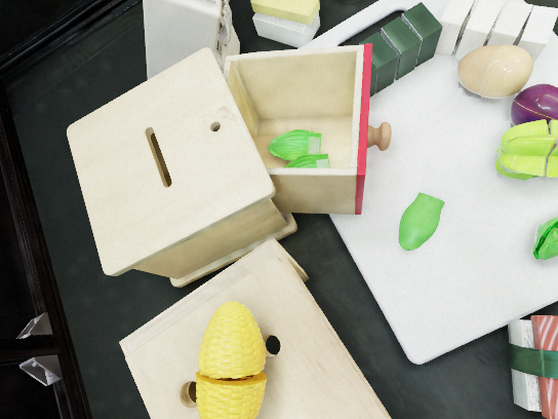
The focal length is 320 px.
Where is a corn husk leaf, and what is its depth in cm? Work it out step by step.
Location: (424, 224)
Edges: (405, 249), (432, 196)
Apparent size = √((432 − 405)² + (249 − 196)²) = 59 px
True size ≈ 5.6 cm
Distance from the camera = focal length × true size / apparent size = 320 × 5.6 / 59 = 30.4 cm
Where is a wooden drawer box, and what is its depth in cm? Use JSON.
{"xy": [196, 145], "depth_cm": 25.7}
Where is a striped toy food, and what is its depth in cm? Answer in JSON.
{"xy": [537, 388], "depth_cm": 24.7}
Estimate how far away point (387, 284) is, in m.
0.303
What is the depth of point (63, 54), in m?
0.475
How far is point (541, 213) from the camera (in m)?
0.286
